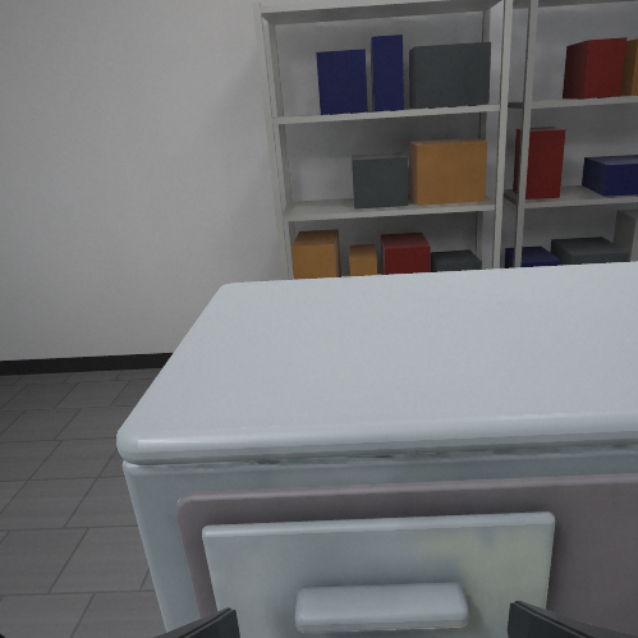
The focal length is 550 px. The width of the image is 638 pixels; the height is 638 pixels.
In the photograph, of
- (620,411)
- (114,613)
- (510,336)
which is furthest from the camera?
(114,613)

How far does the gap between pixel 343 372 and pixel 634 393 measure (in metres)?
0.09

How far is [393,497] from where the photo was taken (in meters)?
0.15

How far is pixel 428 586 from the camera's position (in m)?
0.16

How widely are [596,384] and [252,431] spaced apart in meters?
0.10

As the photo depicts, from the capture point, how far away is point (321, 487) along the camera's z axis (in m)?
0.16

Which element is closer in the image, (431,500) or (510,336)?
(431,500)

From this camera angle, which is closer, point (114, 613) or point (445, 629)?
point (445, 629)

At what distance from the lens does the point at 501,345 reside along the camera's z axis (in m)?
0.19

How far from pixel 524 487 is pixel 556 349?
5.4 centimetres

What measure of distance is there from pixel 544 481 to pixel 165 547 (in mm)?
114

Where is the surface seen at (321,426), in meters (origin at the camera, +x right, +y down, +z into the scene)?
(0.001, 0.030, 0.151)

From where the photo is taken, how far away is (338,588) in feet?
0.53

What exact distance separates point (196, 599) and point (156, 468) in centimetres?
4.8

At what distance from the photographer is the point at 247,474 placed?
15.8 centimetres

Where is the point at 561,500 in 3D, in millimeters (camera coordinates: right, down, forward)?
(69, 51, 151)

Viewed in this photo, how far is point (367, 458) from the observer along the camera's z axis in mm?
154

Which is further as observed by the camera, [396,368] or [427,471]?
[396,368]

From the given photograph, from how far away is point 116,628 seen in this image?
1678 millimetres

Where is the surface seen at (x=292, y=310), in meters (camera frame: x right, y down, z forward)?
(-0.011, -0.004, 0.239)

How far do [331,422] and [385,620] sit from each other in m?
0.06

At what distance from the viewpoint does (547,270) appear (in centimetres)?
26.3

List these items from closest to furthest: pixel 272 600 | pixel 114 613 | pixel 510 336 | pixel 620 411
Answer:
pixel 620 411 → pixel 272 600 → pixel 510 336 → pixel 114 613
